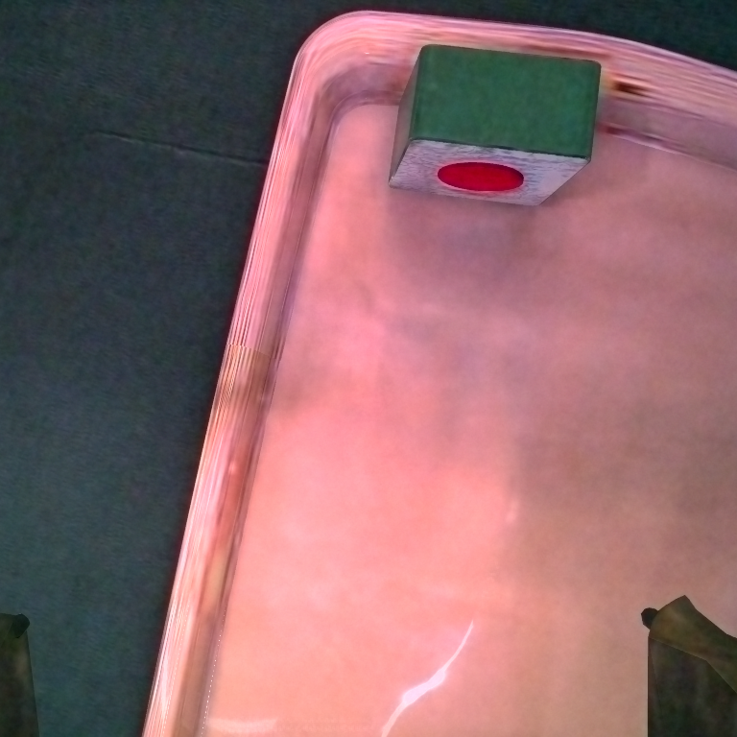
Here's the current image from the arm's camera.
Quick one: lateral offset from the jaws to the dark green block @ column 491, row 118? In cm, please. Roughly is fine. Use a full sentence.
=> Lining my fingers up with the dark green block @ column 491, row 118 takes a sideways move of 4 cm to the right.
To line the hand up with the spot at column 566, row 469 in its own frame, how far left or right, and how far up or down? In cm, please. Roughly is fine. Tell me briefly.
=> Go 7 cm to the right and 4 cm down.
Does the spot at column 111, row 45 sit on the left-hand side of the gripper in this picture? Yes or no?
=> Yes.
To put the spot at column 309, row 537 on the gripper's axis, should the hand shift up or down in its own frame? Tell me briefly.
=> Move down.
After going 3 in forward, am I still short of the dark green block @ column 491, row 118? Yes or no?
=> Yes.
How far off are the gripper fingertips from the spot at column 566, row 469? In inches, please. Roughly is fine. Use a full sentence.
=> The distance from the fingertips to the spot at column 566, row 469 is 5 in.
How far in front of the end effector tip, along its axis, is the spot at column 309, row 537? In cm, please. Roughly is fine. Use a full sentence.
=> Measured along the approach axis, the fingertips are short of the spot at column 309, row 537 by 10 cm.
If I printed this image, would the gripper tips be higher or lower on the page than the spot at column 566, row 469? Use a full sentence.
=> In the image, the gripper tips appear lower than the spot at column 566, row 469.
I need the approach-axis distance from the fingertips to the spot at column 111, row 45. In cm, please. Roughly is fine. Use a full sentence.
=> For the fingertips to be even with the spot at column 111, row 45, the arm must advance 16 cm.
